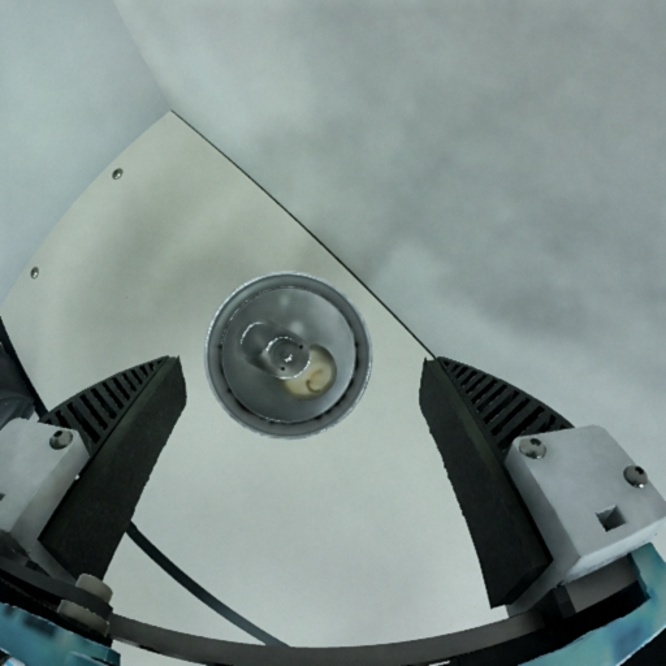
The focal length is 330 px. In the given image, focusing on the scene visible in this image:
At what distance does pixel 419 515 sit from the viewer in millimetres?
249

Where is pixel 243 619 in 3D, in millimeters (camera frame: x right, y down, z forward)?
(-87, 281, 233)

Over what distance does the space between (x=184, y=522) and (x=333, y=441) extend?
0.509 feet

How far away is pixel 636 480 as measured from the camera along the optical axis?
45mm

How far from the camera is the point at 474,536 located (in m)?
0.068

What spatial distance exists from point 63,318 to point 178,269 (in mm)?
138

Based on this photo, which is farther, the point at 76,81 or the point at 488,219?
the point at 76,81

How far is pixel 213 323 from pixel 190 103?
0.235m

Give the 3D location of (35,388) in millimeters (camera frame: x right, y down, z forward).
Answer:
(-305, 57, 243)

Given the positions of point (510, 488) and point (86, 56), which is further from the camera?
point (86, 56)

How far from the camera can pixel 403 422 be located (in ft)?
0.837

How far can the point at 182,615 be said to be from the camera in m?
0.230

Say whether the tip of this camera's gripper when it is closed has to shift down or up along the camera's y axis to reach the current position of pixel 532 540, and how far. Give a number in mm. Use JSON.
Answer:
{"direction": "down", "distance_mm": 22}

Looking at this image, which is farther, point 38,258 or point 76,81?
point 38,258

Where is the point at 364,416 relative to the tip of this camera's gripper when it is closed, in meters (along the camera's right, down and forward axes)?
(0.038, 0.047, 0.127)

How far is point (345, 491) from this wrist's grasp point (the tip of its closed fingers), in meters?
0.165

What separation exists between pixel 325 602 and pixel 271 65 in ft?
1.262

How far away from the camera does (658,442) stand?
3.18 inches

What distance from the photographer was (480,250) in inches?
4.30

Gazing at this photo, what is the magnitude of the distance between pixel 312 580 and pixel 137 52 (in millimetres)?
495

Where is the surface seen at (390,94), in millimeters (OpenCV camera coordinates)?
(17, -70, 79)

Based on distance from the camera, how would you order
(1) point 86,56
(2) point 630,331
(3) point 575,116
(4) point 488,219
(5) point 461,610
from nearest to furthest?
1. (3) point 575,116
2. (2) point 630,331
3. (4) point 488,219
4. (1) point 86,56
5. (5) point 461,610

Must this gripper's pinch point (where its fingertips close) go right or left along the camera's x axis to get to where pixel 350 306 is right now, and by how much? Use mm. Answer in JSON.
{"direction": "right", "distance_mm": 18}

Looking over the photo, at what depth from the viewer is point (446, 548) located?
24.7cm

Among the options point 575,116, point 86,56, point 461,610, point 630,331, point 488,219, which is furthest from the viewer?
point 461,610

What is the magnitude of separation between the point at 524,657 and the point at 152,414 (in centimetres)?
11.7

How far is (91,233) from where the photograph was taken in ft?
0.846
